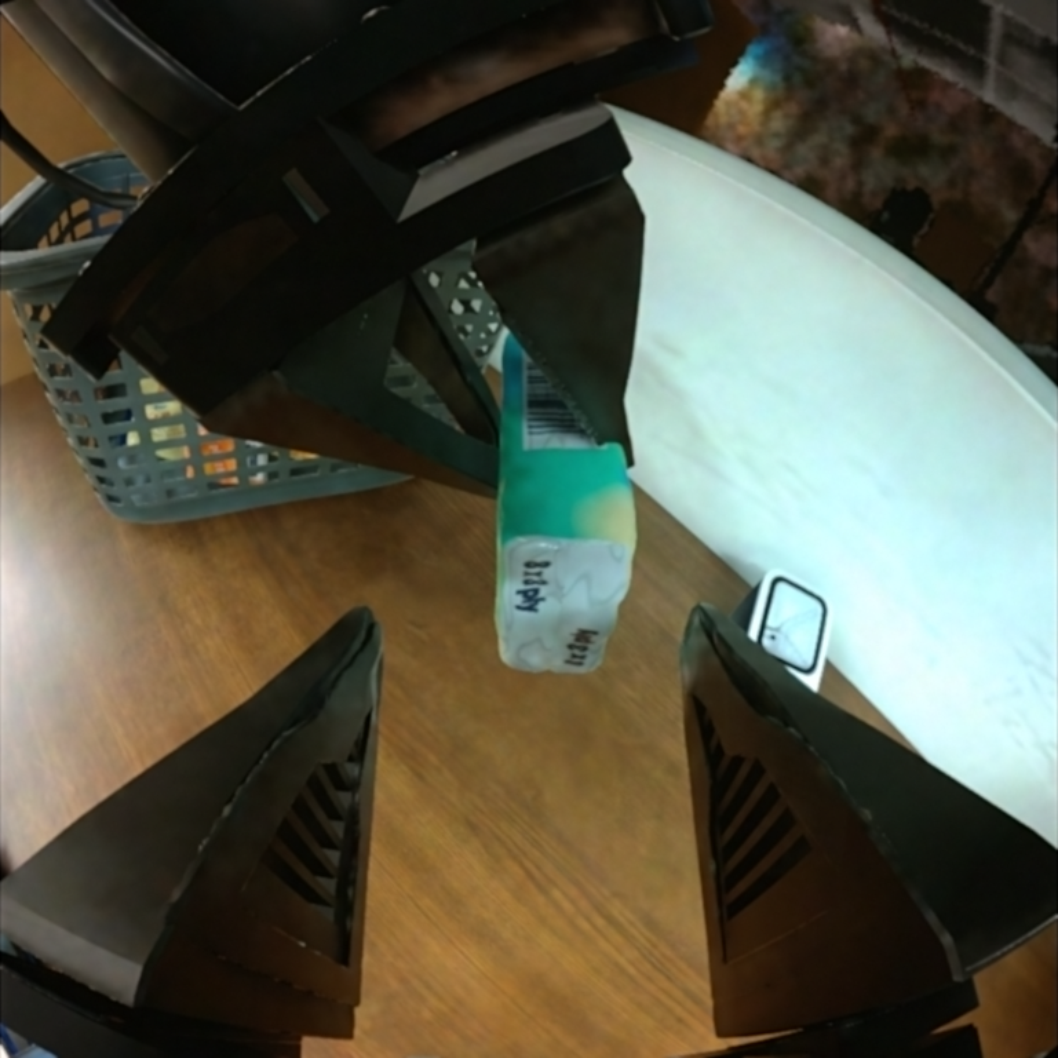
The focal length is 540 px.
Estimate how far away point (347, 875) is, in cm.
7.4
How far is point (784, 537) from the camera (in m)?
0.531
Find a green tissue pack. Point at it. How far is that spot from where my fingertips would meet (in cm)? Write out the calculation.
Where the fingertips would meet: at (535, 632), depth ~ 9.8 cm
Green tissue pack: at (576, 564), depth ~ 9.4 cm
Ahead = object depth - fingertip depth = 9.4 - 9.8 = -0.4 cm
Right of the fingertips ~ 0.7 cm
Down from the fingertips ~ -1.3 cm
Total distance = sqrt(ahead**2 + right**2 + down**2) = sqrt((-0.4)**2 + 0.7**2 + (-1.3)**2) = 1.5 cm
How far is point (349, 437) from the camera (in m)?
0.083
